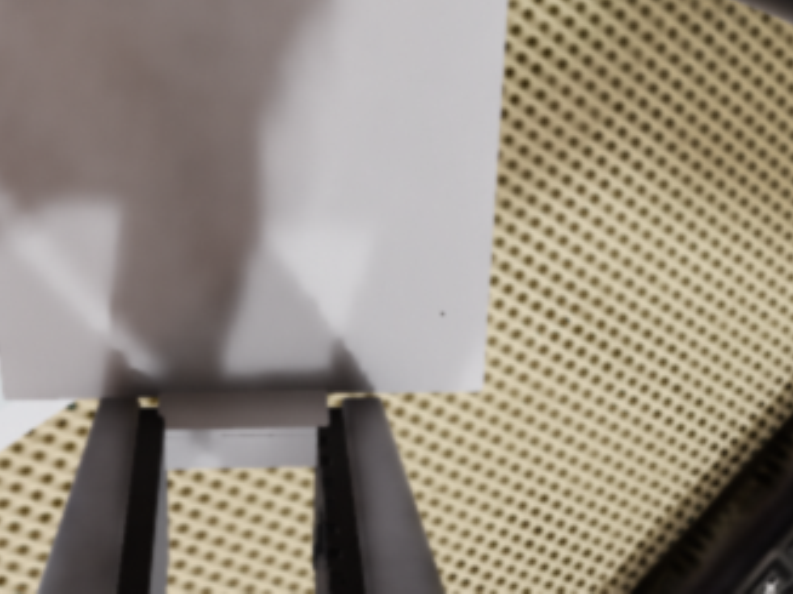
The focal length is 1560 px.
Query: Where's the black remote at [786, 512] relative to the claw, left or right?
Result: right
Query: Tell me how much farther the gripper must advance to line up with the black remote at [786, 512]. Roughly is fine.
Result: 19 cm
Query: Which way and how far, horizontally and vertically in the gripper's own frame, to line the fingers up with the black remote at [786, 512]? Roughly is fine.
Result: 14 cm right; 12 cm down
